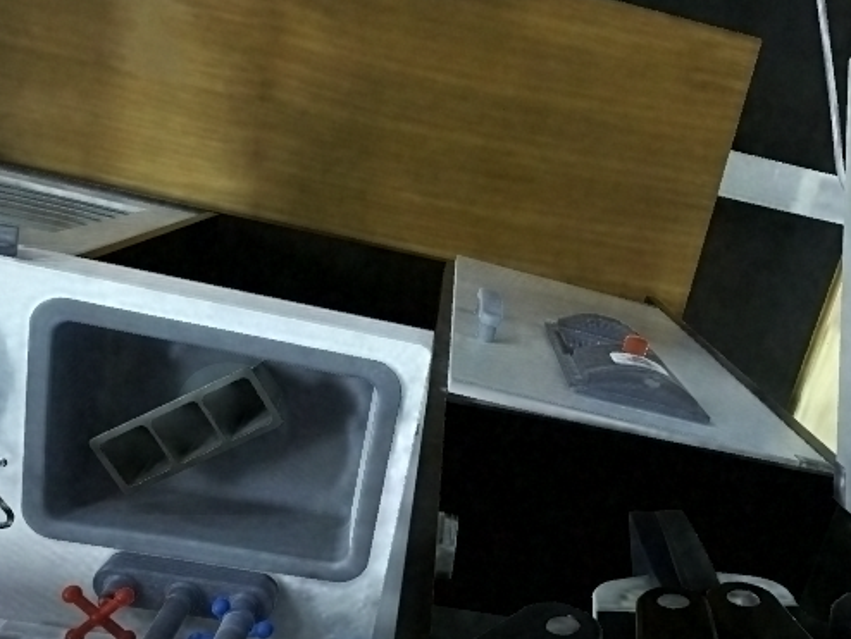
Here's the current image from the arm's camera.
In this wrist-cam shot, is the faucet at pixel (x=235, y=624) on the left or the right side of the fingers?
left
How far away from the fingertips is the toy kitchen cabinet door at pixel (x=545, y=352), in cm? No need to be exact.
45 centimetres
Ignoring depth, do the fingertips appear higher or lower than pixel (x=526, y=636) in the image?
higher
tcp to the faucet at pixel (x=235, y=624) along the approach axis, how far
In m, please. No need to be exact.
0.27 metres
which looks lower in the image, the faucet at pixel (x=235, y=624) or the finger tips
the faucet at pixel (x=235, y=624)
